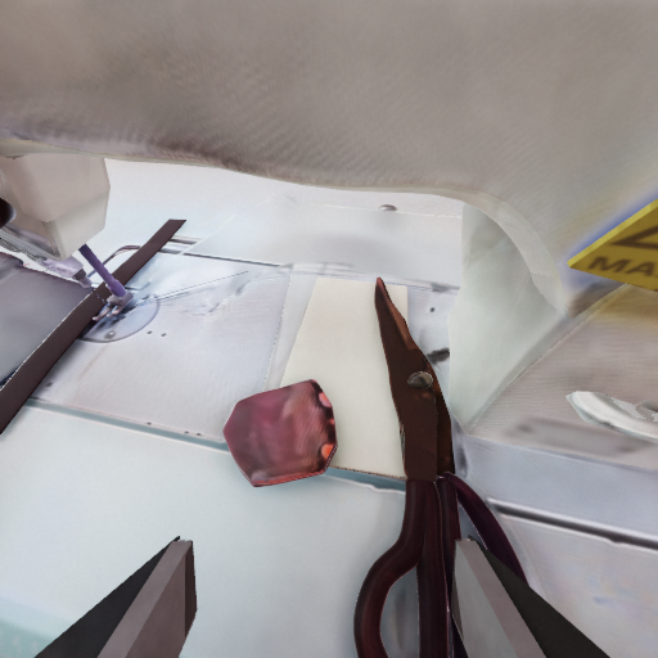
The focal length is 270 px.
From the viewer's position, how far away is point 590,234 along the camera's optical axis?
0.07 metres

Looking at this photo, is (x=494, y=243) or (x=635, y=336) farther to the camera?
(x=494, y=243)

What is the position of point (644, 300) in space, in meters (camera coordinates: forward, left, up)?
(0.076, -0.090, 0.008)

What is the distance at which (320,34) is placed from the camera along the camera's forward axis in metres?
0.06

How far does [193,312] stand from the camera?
0.794 ft

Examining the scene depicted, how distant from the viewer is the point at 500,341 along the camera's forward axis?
0.384ft

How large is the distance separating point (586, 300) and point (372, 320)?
15.0 centimetres

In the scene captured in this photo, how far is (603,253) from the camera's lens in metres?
0.07

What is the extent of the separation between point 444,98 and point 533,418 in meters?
0.15

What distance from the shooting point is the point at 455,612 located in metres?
0.09

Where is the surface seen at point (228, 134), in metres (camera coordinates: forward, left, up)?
(0.080, 0.030, 0.058)

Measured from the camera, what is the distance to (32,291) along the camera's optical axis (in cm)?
25.7

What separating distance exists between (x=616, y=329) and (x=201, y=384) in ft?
0.72

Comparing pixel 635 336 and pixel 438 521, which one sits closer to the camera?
pixel 635 336

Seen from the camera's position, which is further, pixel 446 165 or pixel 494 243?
pixel 494 243

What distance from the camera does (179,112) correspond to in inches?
3.04

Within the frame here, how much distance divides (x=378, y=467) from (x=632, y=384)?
0.12m
